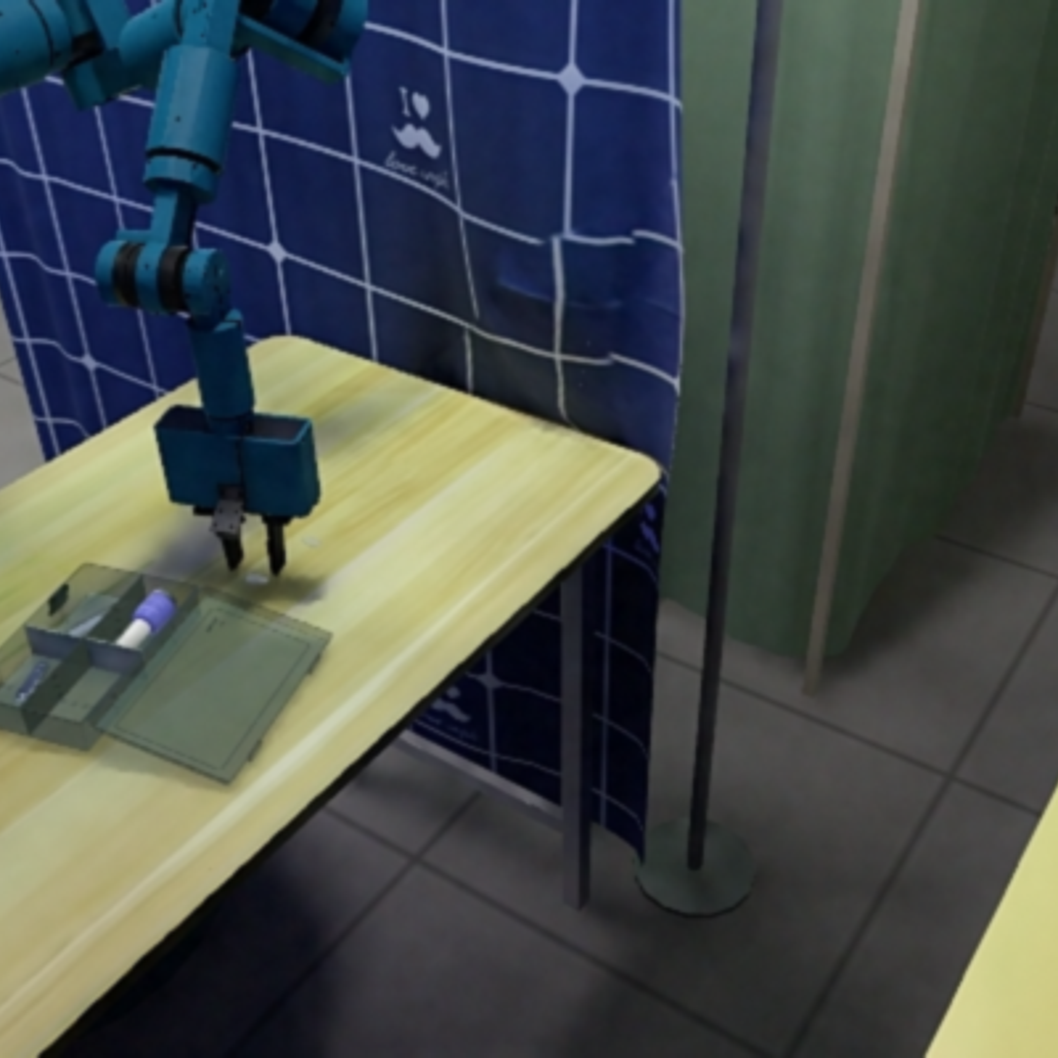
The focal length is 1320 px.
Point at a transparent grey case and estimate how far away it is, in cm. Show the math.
Location: (244, 673)
Edge pixels: (10, 635), (287, 702)
Apparent span = √((287 − 10)² + (702 − 635)²) = 285 px
Actual span ≈ 27.2 cm
Depth = focal length × actual span ÷ apparent span = 1320 × 27.2 ÷ 285 = 126.0 cm
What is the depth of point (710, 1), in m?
1.748
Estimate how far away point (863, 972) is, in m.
1.801
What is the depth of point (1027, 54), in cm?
196.8
